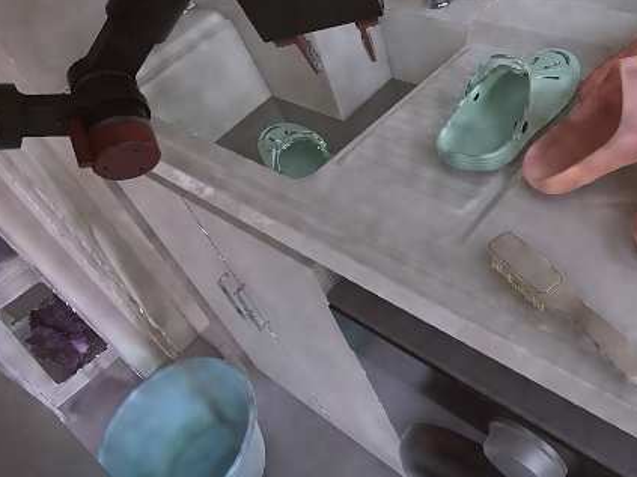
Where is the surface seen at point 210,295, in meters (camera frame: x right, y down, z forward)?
(-0.232, 0.122, 1.436)

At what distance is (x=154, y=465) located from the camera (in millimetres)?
1682

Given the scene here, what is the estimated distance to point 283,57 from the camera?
1104 millimetres

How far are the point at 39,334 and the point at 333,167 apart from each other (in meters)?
1.374

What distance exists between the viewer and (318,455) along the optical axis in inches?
63.41

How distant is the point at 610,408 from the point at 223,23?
0.933m

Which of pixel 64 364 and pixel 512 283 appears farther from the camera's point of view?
pixel 64 364

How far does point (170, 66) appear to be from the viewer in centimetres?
110.1

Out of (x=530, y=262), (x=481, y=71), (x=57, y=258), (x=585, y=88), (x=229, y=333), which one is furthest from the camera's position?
(x=229, y=333)

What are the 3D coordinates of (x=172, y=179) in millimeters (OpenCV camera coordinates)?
(-204, -86, 924)

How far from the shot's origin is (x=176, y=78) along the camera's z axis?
3.646ft

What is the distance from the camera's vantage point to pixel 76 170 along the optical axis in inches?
53.12

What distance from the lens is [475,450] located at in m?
0.790

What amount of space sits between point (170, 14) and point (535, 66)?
44.2cm

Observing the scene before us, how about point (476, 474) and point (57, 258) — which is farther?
point (57, 258)

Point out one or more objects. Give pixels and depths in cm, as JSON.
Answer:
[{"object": "light green clog", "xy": [515, 118], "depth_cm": 74.6}, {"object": "scrub brush", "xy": [538, 288], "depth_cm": 55.0}, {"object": "pink slipper", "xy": [595, 142], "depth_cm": 60.8}, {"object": "light blue basin", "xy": [190, 459], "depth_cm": 171.9}]

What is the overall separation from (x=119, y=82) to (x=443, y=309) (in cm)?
38.4

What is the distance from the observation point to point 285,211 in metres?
0.745
